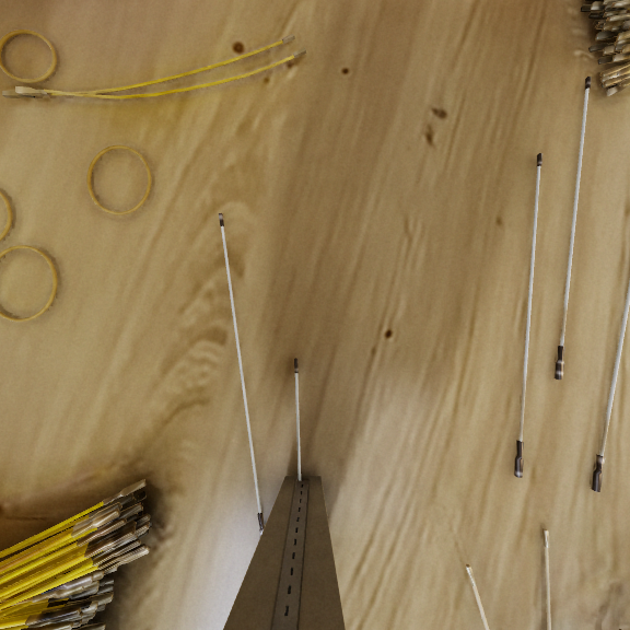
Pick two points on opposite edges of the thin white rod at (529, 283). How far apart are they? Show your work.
Actual size ≈ 13.4 cm
Opposite edges: (518, 477), (537, 154)
Size in pixels = √((537 - 518)² + (477 - 154)²) = 324 px
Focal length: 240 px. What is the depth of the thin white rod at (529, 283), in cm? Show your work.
Depth = focal length · actual size / size in pixels = 240 · 13.4 / 324 = 9.9 cm
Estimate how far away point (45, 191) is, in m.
0.106
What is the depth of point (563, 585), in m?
0.092
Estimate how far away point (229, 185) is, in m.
0.106
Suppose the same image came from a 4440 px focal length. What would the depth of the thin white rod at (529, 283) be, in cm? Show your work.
Depth = focal length · actual size / size in pixels = 4440 · 13.4 / 324 = 183.6 cm
